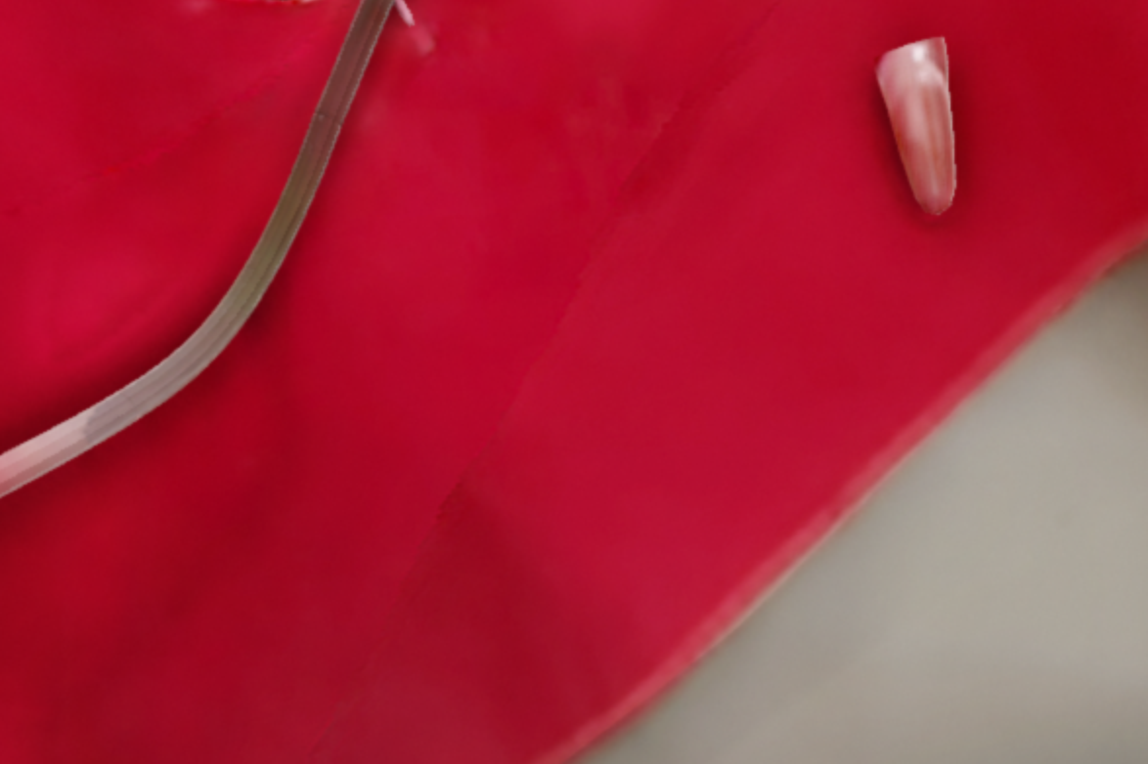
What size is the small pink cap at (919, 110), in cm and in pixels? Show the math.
Actual size: about 2.9 cm
Opposite edges: (907, 45), (940, 212)
Apparent size = sqrt((940 - 907)^2 + (212 - 45)^2) = 170 px
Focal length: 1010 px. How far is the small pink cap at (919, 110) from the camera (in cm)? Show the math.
Depth = focal length * actual size / apparent size = 1010 * 2.9 / 170 = 17.2 cm
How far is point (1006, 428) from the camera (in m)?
0.196
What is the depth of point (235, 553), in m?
0.170
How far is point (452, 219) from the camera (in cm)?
17.5
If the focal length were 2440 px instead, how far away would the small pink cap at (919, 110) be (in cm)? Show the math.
Depth = focal length * actual size / apparent size = 2440 * 2.9 / 170 = 41.6 cm
